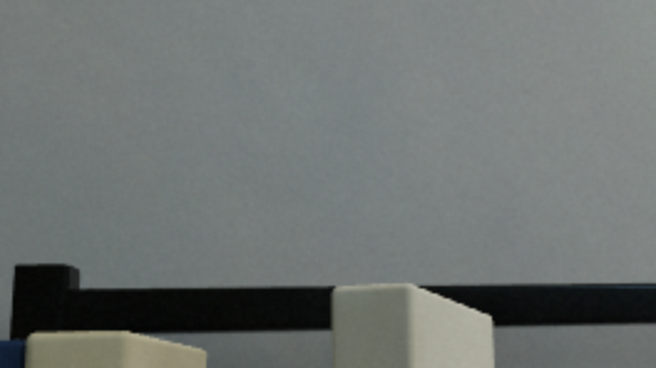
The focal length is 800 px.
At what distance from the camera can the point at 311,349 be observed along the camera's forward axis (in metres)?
0.41

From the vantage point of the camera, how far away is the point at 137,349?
0.21m

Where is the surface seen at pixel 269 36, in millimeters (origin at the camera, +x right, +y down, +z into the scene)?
(-28, -78, 443)

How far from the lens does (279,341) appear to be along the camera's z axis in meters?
0.41

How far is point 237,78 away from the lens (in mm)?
438

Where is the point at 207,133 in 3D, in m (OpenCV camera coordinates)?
(-0.059, -0.025, 0.431)

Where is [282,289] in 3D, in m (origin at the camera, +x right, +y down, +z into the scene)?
(-0.019, 0.048, 0.364)

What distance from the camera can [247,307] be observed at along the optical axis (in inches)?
14.26

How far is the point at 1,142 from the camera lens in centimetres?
42.9

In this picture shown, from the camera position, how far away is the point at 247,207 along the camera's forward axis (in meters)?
0.42

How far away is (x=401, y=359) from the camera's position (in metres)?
0.21

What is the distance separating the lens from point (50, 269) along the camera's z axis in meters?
0.36
